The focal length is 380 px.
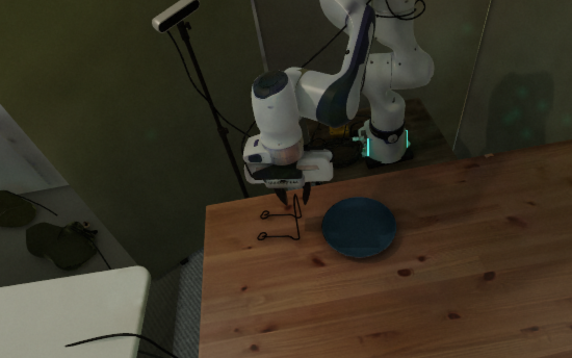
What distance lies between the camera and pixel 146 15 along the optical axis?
3.984 ft

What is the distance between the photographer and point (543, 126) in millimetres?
1316

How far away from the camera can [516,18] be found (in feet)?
4.410

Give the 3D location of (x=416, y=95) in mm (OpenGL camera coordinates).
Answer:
(612, 389, -1743)

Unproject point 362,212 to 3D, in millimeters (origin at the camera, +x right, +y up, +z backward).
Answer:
(214, -95, -1034)

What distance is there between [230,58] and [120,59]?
1.304 ft

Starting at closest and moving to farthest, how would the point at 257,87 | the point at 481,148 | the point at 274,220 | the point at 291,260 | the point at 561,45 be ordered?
the point at 257,87, the point at 291,260, the point at 274,220, the point at 561,45, the point at 481,148

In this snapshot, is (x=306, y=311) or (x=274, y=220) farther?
(x=274, y=220)

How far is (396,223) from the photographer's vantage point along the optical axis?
99.8 centimetres

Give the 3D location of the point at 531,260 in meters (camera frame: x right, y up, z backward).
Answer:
(0.587, -0.195, -0.864)

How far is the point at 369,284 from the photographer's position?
889 mm

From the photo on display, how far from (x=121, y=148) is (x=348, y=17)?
0.985 meters

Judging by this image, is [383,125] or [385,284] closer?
[385,284]

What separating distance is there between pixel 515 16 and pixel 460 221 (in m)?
0.880

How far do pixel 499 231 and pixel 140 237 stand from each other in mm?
1391

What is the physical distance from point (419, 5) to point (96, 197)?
142.7cm

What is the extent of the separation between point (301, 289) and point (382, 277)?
19.9cm

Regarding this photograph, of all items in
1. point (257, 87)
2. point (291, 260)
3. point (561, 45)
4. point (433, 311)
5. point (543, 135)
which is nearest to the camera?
point (257, 87)

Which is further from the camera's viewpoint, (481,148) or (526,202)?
(481,148)

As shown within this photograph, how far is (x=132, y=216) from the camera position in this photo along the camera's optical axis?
158.3 cm

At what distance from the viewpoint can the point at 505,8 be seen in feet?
4.559

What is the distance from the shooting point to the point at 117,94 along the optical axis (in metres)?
1.288

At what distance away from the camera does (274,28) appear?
148.9cm
